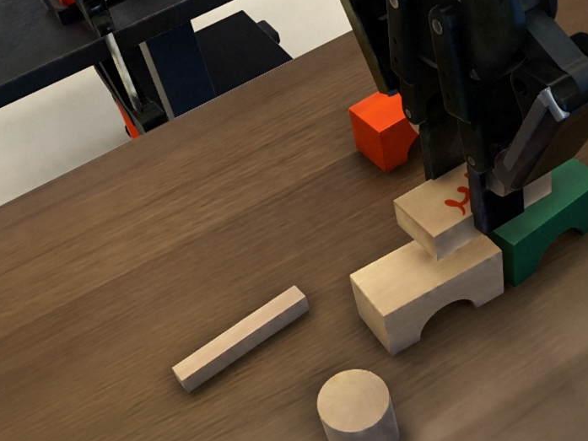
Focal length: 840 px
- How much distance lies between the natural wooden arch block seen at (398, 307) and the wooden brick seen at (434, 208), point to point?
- 0.045 metres
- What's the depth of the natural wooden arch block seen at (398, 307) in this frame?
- 0.358 metres
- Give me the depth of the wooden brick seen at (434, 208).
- 0.350 metres
